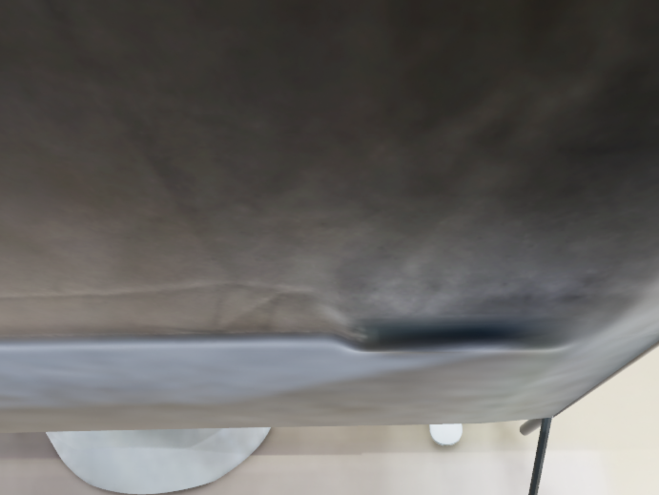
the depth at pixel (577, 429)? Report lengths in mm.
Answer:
about 1107 millimeters
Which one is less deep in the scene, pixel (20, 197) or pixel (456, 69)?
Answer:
pixel (456, 69)
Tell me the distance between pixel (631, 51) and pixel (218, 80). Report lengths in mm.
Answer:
about 142 millimeters
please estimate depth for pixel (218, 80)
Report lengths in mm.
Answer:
about 182 millimeters
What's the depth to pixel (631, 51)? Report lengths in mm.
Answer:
about 162 millimeters
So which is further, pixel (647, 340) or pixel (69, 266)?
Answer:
pixel (647, 340)
